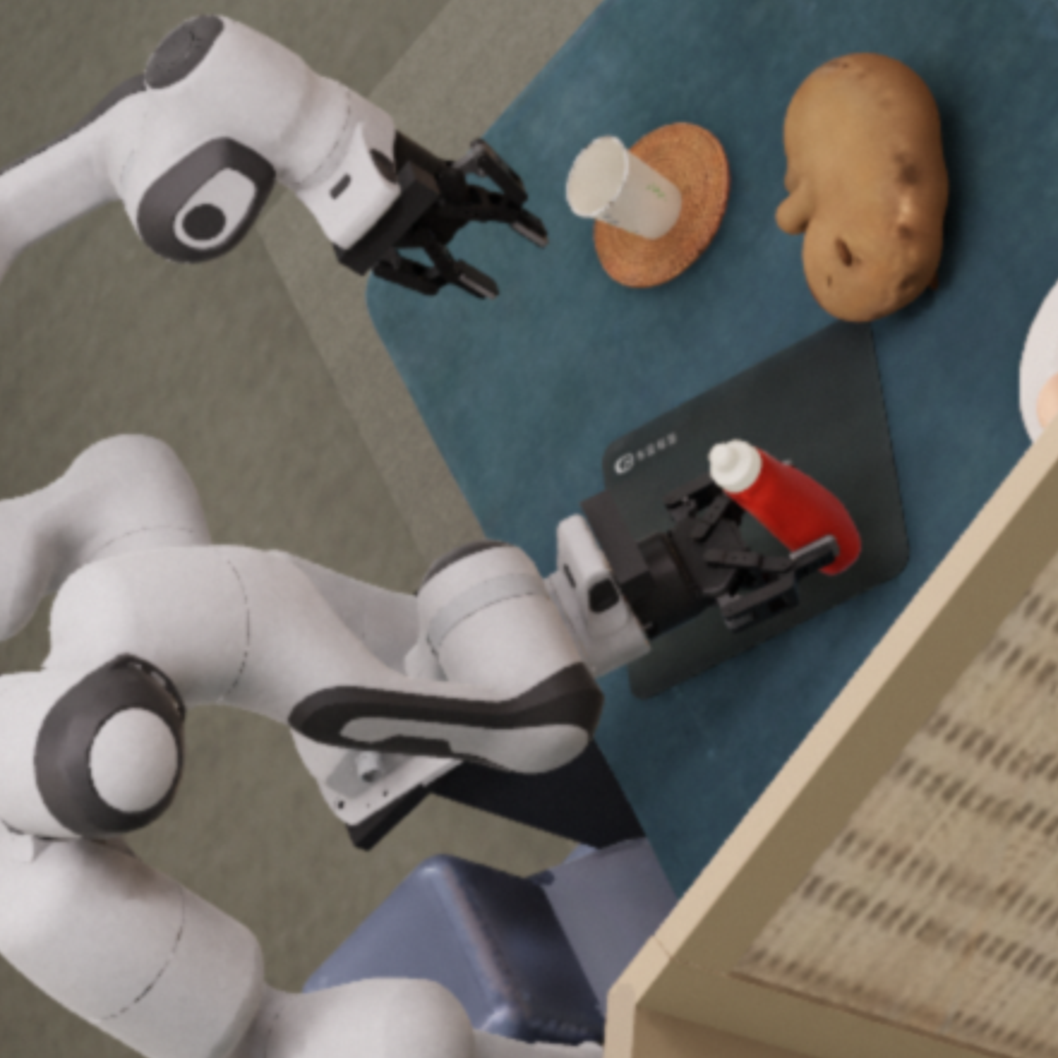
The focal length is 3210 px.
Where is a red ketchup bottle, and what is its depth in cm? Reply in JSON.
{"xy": [804, 519], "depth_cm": 246.9}
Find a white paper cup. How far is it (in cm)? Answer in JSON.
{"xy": [636, 200], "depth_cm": 279.1}
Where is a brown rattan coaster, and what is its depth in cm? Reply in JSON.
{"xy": [694, 231], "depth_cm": 281.6}
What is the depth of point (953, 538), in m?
2.53
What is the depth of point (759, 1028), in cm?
134.0
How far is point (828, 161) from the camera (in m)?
2.60
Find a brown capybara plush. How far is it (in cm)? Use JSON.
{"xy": [836, 135], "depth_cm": 259.3}
